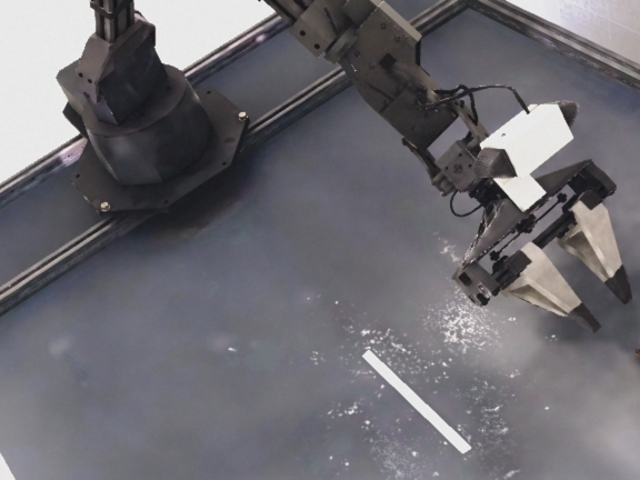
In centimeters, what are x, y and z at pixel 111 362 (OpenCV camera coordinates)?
(-20.9, 12.3, 107.0)

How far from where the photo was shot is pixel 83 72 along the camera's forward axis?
109.6 centimetres

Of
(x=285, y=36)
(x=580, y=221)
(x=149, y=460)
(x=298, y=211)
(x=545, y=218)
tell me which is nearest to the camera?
(x=580, y=221)

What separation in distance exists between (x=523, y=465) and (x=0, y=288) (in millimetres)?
613

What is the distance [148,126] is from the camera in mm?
1134

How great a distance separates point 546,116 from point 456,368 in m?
0.262

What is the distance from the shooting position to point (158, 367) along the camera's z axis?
3.438ft

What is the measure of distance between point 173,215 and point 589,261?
0.502 m

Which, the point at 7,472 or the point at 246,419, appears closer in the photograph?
the point at 246,419

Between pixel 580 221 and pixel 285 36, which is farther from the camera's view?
pixel 285 36

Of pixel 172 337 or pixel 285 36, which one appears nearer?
pixel 172 337

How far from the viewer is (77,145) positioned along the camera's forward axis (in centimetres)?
132.0

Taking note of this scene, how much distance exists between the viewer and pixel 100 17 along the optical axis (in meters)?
1.059

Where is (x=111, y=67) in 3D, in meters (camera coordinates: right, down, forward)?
(-0.215, -0.179, 1.101)

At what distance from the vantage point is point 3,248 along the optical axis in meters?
1.248

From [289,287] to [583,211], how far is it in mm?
329

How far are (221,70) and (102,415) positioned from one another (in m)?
0.534

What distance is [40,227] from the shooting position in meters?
1.257

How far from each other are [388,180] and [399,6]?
329 millimetres

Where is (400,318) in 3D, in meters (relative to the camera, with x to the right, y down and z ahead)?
(0.076, 0.074, 1.005)

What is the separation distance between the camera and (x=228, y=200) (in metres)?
1.196

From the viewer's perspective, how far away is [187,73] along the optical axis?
1361mm

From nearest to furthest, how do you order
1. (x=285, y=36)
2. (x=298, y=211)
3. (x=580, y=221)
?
(x=580, y=221) → (x=298, y=211) → (x=285, y=36)
